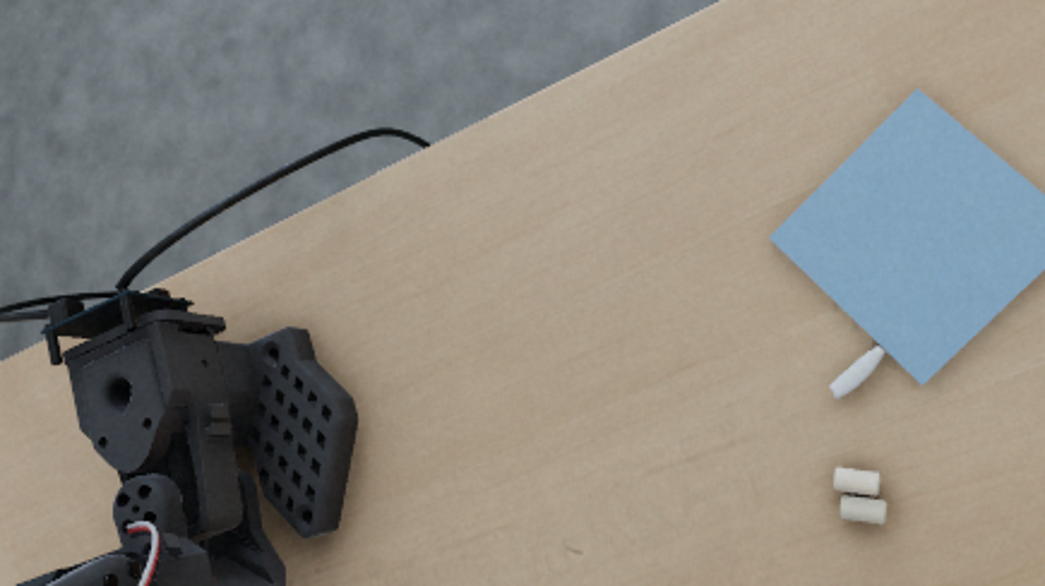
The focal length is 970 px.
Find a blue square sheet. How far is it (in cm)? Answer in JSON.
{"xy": [950, 226], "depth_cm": 34.3}
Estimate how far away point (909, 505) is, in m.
0.337
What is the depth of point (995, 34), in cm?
34.9
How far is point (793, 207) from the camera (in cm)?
36.3
